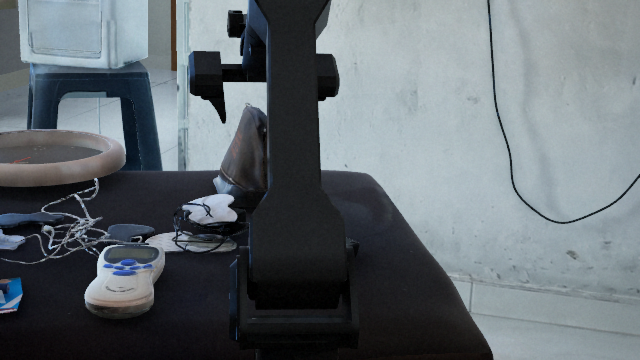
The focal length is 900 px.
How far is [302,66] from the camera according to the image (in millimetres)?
711

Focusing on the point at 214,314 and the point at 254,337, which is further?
the point at 214,314

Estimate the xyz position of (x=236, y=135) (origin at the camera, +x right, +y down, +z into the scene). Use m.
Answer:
(-0.113, -0.060, 1.221)

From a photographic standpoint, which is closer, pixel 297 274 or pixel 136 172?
pixel 297 274

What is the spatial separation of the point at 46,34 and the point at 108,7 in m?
0.186

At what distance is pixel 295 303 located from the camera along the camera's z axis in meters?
0.641

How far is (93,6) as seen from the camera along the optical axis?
2221 millimetres

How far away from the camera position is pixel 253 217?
0.647m

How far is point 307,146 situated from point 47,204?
0.581 metres

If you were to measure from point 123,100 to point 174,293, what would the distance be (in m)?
1.695

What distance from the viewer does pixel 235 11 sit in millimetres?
1141

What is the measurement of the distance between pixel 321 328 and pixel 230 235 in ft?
1.525

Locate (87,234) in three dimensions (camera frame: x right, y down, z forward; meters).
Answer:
(-0.273, 0.064, 1.056)

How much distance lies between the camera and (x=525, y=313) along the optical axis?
2003 mm

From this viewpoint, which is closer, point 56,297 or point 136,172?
point 56,297

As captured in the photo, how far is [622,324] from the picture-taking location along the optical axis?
1954 mm

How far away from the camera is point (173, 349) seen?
807mm
